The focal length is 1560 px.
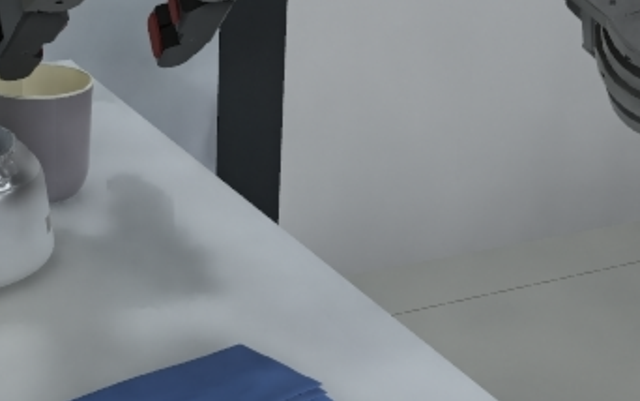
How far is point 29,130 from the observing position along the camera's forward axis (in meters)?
1.29

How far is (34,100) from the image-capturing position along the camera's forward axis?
128.0 centimetres

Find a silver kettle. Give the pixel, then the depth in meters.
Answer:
(0, 222), 1.160 meters

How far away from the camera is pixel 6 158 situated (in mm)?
1180

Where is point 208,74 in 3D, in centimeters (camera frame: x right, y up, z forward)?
(-12.9, 14.6, 182.2)

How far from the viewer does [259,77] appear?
1854mm

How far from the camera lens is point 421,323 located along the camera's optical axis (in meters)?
3.19

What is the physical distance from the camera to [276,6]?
1.83 m

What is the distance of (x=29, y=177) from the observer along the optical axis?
3.894ft

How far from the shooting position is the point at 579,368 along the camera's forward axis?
302.3cm
